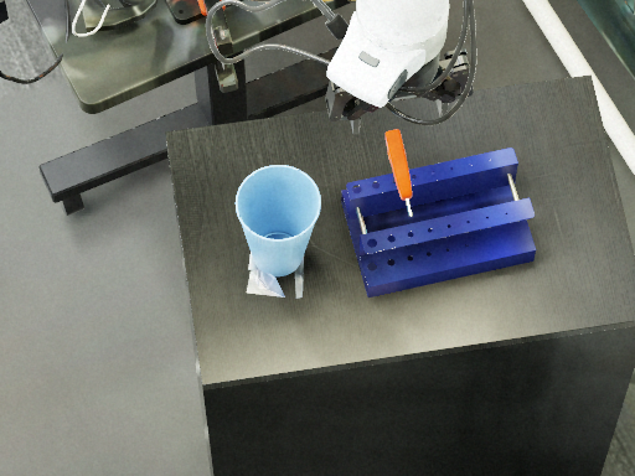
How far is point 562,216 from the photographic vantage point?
8.480 ft

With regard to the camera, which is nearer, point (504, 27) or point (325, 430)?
point (325, 430)

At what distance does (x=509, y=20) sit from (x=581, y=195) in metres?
1.251

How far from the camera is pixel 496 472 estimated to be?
9.554 feet

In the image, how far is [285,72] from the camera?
11.979ft

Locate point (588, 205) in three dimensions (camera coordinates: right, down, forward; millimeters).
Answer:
(305, -37, 2591)

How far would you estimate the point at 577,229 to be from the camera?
2577 millimetres

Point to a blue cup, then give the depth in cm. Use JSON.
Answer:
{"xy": [272, 234], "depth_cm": 257.0}

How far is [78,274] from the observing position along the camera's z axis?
3609 millimetres

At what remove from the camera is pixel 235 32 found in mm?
2796

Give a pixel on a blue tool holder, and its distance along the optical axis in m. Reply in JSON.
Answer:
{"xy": [484, 229], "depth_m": 2.545}

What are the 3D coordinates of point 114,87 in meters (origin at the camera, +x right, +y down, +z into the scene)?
(-0.243, -0.181, 2.764)

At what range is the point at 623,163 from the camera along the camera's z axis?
3691mm

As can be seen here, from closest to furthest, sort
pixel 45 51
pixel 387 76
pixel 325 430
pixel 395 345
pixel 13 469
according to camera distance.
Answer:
pixel 387 76, pixel 395 345, pixel 325 430, pixel 13 469, pixel 45 51

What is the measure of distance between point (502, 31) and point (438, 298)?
4.372 feet

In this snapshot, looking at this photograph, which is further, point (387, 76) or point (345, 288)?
point (345, 288)

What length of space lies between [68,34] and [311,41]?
1043mm

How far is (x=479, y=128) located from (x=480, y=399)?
0.316 meters

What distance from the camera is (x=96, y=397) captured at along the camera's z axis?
3.518 metres
